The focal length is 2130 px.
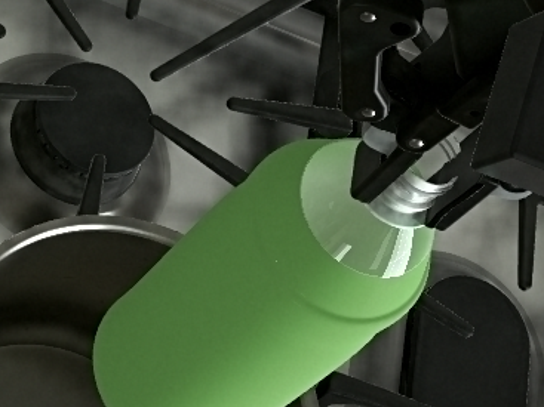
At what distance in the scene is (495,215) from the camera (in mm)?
1226

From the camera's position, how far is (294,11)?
1.187 metres

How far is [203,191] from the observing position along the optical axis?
1.141 m

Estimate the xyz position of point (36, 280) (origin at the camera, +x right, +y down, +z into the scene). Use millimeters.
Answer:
(-103, 34, 928)

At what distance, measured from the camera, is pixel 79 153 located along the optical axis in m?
1.064

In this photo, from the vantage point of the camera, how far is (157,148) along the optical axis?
1136mm

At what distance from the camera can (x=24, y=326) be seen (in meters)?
0.960

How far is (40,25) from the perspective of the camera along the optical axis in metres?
1.138

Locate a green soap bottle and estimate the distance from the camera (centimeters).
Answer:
(282, 268), 69.2 centimeters

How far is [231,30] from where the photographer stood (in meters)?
1.100

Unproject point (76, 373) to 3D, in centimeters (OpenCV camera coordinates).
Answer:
(-8.8, 7.7, 96.4)
